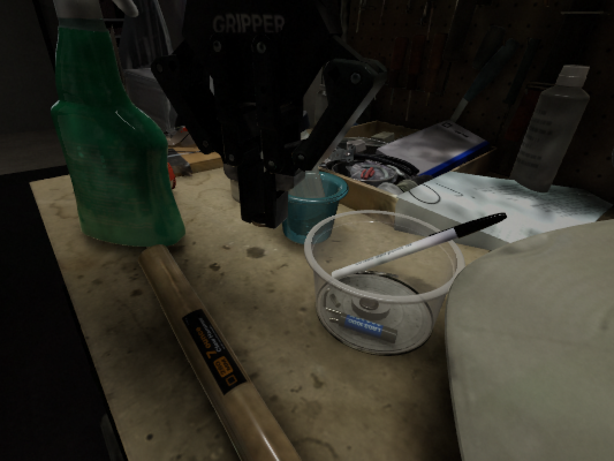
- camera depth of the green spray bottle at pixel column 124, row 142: 29.8 cm
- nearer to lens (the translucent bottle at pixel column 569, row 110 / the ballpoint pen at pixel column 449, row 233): The ballpoint pen
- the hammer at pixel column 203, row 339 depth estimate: 22.9 cm
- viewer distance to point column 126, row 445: 18.7 cm
